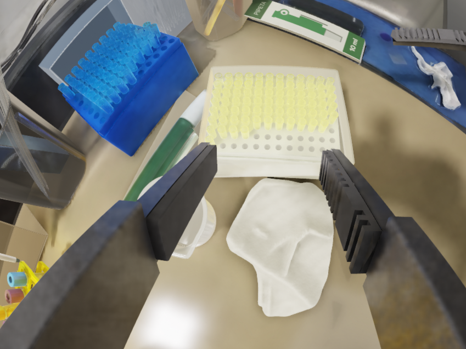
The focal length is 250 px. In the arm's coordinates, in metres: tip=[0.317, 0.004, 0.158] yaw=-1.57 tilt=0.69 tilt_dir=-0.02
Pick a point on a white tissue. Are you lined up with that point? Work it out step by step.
White tissue: pixel (284, 267)
Going straight down, the gripper lands at: (266, 211)
Gap right in the image ~ 0.019 m
Gap up in the image ~ -0.052 m
Image right, in the arm's axes = (cos(yaw), sin(yaw)) = (cos(-1.57), sin(-1.57)) = (0.001, -1.000)
Image up, in the arm's axes = (-sin(yaw), cos(yaw)) = (1.000, 0.001)
Move = gap right * image right + gap up * image up = 0.019 * (0.001, -1.000) + (-0.052) * (1.000, 0.001) = (-0.052, -0.019) m
New position = tip + move = (0.317, 0.004) + (-0.052, -0.019) = (0.265, -0.015) m
Length of the move = sqrt((-0.052)**2 + (-0.019)**2) = 0.055 m
Lined up (within 0.02 m)? 0.055 >= 0.02, so no
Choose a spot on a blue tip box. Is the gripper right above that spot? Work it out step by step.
Blue tip box: pixel (130, 65)
Going straight down, the gripper lands at: (266, 211)
Gap right in the image ~ -0.140 m
Gap up in the image ~ 0.122 m
Image right, in the arm's axes = (cos(yaw), sin(yaw)) = (cos(-1.57), sin(-1.57)) = (0.001, -1.000)
Image up, in the arm's axes = (-sin(yaw), cos(yaw)) = (1.000, 0.001)
Move = gap right * image right + gap up * image up = -0.140 * (0.001, -1.000) + 0.122 * (1.000, 0.001) = (0.122, 0.140) m
New position = tip + move = (0.317, 0.004) + (0.122, 0.140) = (0.439, 0.144) m
Length of the move = sqrt(0.122**2 + 0.140**2) = 0.186 m
Lined up (within 0.02 m)? 0.186 >= 0.02, so no
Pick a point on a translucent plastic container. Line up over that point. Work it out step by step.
Translucent plastic container: pixel (226, 1)
Going straight down, the gripper lands at: (266, 211)
Gap right in the image ~ -0.060 m
Gap up in the image ~ 0.235 m
Image right, in the arm's axes = (cos(yaw), sin(yaw)) = (cos(-1.57), sin(-1.57)) = (0.001, -1.000)
Image up, in the arm's axes = (-sin(yaw), cos(yaw)) = (1.000, 0.001)
Move = gap right * image right + gap up * image up = -0.060 * (0.001, -1.000) + 0.235 * (1.000, 0.001) = (0.235, 0.060) m
New position = tip + move = (0.317, 0.004) + (0.235, 0.060) = (0.552, 0.064) m
Length of the move = sqrt(0.235**2 + 0.060**2) = 0.243 m
Lined up before moving (within 0.02 m)? 0.243 >= 0.02, so no
